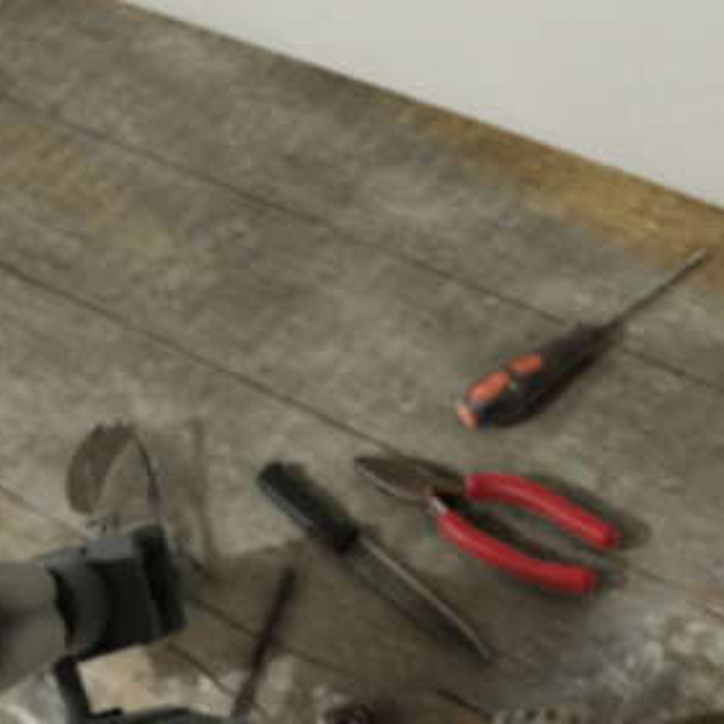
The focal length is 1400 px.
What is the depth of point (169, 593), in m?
0.851
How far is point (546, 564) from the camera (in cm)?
89.7
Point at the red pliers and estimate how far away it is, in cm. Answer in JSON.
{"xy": [417, 487], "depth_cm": 94.1}
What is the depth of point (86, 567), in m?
0.833
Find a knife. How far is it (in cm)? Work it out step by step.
Pixel: (368, 557)
Endpoints: (261, 470), (488, 661)
Size in pixels = √((488 - 261)² + (661 - 470)²) = 297 px
Actual size ≈ 20.8 cm
Depth = focal length · actual size / size in pixels = 1400 · 20.8 / 297 = 98.0 cm
